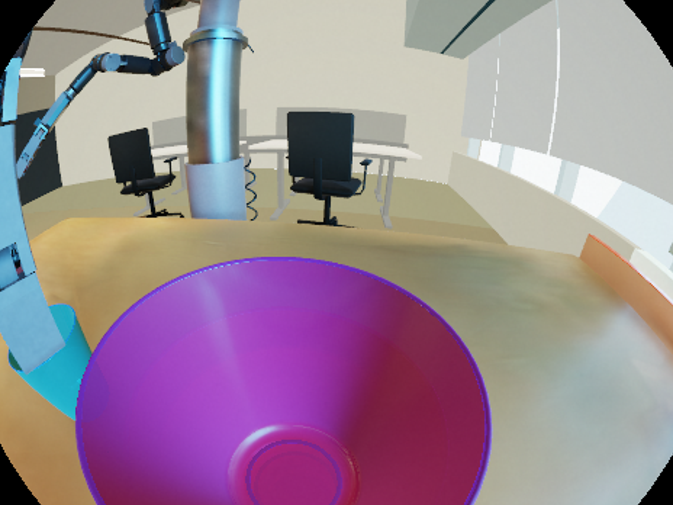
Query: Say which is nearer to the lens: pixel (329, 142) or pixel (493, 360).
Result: pixel (493, 360)
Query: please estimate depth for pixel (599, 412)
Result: ~142 mm
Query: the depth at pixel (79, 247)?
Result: ~390 mm
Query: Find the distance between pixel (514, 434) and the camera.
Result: ~152 mm
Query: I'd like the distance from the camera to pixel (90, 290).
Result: ~277 mm
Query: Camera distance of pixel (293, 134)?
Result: ~1590 mm
